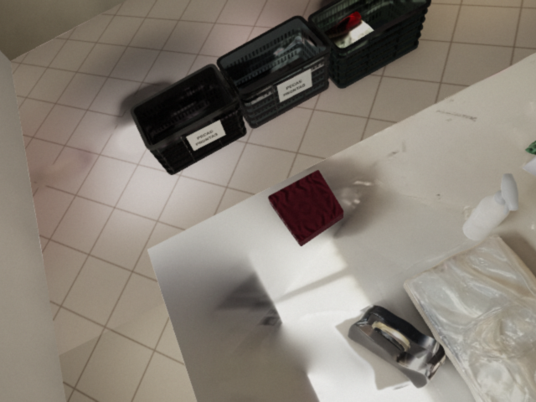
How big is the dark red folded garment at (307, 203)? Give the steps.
Actual size ≈ 15.7 cm
Edge pixels: (283, 220), (330, 189)
Apparent size = √((330 - 283)² + (220 - 189)²) = 56 px
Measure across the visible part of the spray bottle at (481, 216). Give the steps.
Actual size ≈ 6.8 cm
Edge pixels: (474, 209), (494, 229)
Apparent size = √((494 - 474)² + (229 - 209)²) = 28 px
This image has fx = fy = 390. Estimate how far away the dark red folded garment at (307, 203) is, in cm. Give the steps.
Depth = focal length · actual size / apparent size = 390 · 15.7 / 56 = 109.3 cm
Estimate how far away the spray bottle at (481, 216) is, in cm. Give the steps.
Depth = focal length · actual size / apparent size = 390 · 6.8 / 28 = 94.7 cm
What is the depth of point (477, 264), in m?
0.92
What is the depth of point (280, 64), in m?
2.42
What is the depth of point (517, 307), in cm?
85.2
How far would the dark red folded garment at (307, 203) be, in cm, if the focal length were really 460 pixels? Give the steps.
Depth = focal length · actual size / apparent size = 460 · 15.7 / 56 = 129.0 cm
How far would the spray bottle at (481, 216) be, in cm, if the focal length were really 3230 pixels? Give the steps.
Depth = focal length · actual size / apparent size = 3230 · 6.8 / 28 = 784.4 cm
